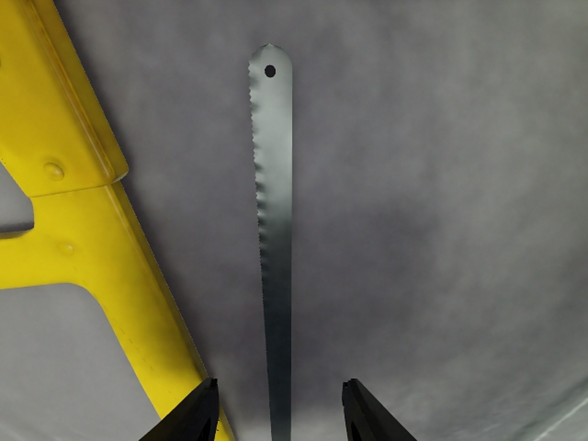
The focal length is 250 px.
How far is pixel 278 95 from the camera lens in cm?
6.8

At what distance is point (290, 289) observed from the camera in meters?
0.10

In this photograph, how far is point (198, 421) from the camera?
2.87 inches

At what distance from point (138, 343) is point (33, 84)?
0.09 meters

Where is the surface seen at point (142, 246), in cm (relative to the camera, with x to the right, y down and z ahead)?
(-5.0, 0.8, 7.9)

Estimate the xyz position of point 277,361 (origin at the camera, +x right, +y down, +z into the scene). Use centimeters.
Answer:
(-0.9, 6.6, 11.8)

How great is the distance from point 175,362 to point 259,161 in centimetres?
9.1

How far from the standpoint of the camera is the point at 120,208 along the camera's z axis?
7.2 cm

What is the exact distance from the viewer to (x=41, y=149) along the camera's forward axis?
61mm

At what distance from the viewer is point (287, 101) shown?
69 millimetres

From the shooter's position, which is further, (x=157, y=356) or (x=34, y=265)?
(x=157, y=356)

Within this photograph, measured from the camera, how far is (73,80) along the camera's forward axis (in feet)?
0.19

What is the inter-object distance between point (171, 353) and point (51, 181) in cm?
7.5

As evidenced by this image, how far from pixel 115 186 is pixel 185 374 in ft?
0.28

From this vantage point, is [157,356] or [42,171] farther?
[157,356]

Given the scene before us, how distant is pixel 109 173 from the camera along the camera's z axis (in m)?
0.07

